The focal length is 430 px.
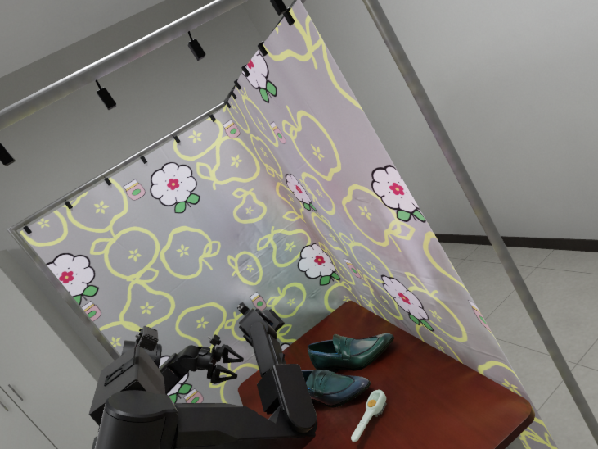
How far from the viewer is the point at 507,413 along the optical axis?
939mm

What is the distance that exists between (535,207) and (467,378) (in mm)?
1856

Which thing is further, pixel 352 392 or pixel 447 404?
pixel 352 392

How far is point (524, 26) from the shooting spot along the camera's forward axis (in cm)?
197.9

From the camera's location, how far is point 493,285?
2.661 meters

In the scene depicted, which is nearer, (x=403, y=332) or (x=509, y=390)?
(x=509, y=390)

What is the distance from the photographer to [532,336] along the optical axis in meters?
2.119

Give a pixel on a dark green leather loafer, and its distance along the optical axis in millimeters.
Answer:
(340, 385), 1288 millimeters

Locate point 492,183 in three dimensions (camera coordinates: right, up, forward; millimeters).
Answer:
(1249, 267, 2738)

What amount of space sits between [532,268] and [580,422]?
1149mm

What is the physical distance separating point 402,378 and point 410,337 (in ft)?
0.594

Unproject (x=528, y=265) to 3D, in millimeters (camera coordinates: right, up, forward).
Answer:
(1432, -253, 2644)

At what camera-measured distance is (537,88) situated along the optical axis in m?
2.106

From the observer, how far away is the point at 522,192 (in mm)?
2580

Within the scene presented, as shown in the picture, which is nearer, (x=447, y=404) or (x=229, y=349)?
(x=447, y=404)

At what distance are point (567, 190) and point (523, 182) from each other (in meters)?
0.252

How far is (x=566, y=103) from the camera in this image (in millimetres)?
2036

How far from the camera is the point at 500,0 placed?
1998 mm
